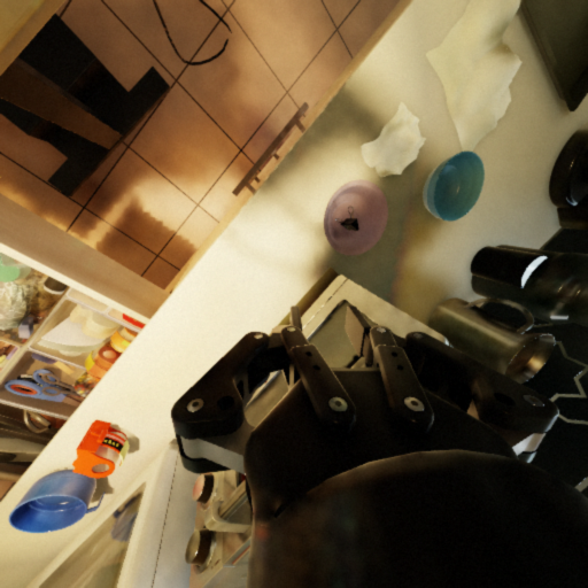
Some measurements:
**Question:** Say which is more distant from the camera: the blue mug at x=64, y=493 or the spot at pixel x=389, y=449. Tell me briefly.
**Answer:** Farther: the blue mug at x=64, y=493

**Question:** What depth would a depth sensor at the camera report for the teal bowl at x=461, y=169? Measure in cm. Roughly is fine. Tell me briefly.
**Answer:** It's 40 cm away.

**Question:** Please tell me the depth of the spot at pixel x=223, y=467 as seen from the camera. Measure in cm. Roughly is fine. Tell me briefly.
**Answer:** Somewhere near 8 cm.

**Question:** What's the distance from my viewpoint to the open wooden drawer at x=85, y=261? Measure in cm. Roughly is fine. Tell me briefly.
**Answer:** Depth: 43 cm.

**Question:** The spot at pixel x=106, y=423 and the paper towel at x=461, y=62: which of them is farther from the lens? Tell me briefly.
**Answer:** The spot at pixel x=106, y=423 is the more distant one.

